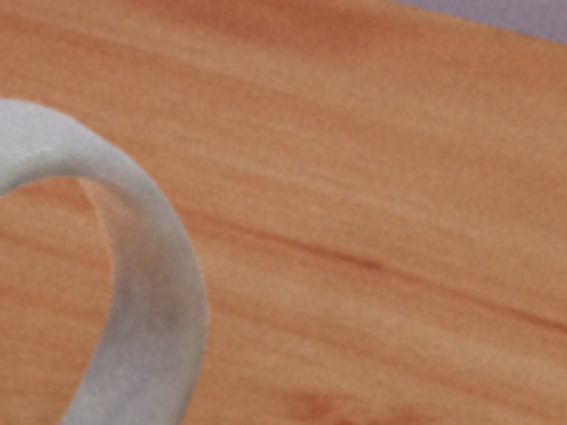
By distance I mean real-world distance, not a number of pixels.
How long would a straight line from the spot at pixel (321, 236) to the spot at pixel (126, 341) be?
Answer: 4.6 in
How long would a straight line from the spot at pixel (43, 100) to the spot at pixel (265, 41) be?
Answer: 1.9 in
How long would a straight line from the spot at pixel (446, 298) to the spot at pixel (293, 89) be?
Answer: 2.9 in
